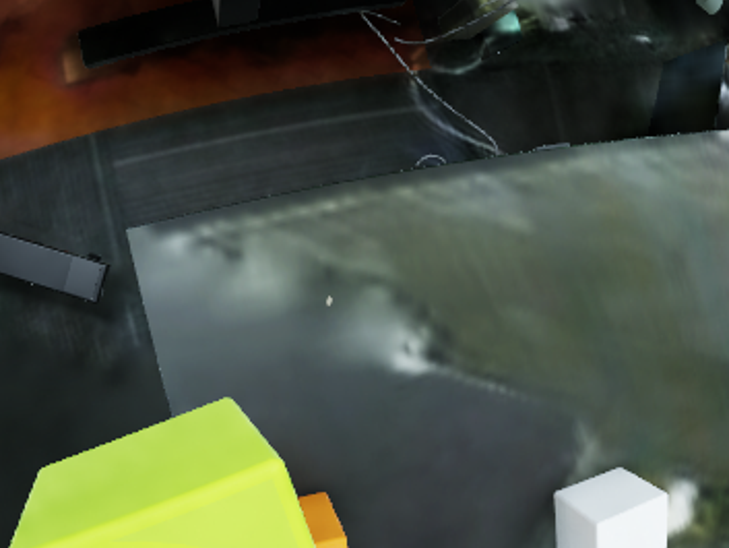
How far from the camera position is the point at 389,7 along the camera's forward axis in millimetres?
1079

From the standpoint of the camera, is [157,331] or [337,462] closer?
[157,331]

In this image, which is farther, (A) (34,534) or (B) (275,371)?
(B) (275,371)

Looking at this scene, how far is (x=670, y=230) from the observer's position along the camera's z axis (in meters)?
0.371

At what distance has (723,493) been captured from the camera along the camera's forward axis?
0.402m

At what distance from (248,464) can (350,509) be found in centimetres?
24.4

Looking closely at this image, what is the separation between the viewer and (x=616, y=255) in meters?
0.360

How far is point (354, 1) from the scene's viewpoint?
1035 mm

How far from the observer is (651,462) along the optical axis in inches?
14.88

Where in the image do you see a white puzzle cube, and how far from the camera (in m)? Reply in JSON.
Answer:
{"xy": [601, 540], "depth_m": 0.305}

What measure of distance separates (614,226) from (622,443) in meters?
0.141

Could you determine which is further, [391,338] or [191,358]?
[391,338]

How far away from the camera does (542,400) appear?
0.351 metres

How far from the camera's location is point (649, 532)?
0.315m

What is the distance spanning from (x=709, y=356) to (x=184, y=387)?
1.171 feet

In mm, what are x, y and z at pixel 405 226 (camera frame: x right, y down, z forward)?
(22, -26, 324)

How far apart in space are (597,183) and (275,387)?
0.754ft

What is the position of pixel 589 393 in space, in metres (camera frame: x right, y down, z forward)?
(0.145, 0.072, 0.360)
